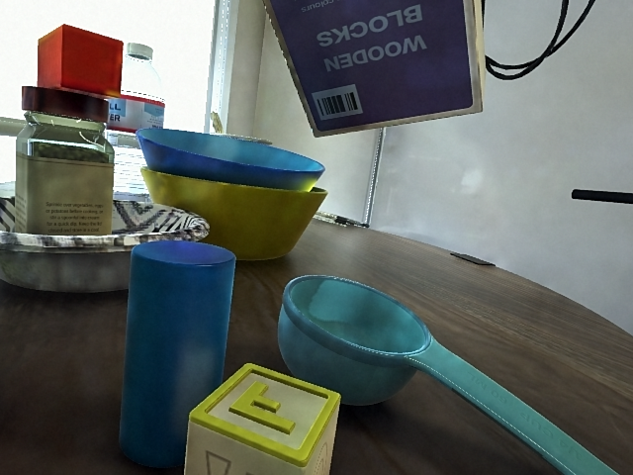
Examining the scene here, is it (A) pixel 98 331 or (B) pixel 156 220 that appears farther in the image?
(B) pixel 156 220

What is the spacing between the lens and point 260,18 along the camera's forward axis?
5.705ft

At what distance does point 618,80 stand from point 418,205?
2.572ft

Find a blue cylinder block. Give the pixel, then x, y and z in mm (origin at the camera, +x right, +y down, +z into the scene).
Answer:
[197, 295], at (-32, 15, 106)

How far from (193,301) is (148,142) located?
0.248 meters

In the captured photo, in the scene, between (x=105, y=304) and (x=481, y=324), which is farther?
(x=481, y=324)

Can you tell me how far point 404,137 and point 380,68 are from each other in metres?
1.450

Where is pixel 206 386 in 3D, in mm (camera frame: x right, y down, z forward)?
(-32, 42, 115)

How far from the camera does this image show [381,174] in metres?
1.722

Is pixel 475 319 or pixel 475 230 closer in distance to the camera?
pixel 475 319

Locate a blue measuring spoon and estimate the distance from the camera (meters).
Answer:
[335, 338], 0.137 meters

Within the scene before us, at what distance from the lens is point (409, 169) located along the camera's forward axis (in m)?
1.686

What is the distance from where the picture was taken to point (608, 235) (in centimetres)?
151.8

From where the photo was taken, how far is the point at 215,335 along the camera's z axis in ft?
0.372

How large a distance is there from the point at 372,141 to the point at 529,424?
65.47 inches

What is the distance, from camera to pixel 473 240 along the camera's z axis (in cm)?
165.2

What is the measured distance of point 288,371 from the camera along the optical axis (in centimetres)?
17.8

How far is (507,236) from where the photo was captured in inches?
63.53

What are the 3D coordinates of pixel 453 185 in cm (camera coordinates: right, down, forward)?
(54.4, -20.7, 164.6)
